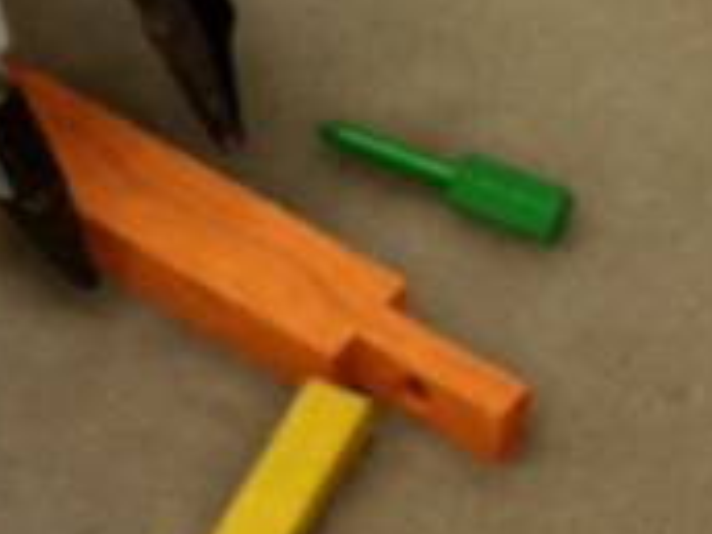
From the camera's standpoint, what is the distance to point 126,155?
4.512 feet

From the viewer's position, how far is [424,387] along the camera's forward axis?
1.345m

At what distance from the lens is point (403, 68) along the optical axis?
1.422 metres

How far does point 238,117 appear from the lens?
1.377 metres

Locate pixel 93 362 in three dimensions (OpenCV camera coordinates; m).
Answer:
(-0.063, 0.023, 1.356)

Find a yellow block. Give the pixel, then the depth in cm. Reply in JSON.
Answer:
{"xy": [312, 453], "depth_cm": 132.5}

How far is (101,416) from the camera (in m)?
1.345

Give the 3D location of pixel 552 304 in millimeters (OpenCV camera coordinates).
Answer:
(48, 9, 1371)

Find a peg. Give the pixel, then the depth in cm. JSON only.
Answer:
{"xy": [540, 221], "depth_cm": 137.4}

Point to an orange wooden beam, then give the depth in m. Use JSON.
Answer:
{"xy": [262, 275], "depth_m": 1.351}

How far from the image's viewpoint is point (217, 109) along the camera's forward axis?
1376 millimetres

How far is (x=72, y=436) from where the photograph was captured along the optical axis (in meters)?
1.340

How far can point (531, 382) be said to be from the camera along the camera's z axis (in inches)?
53.34
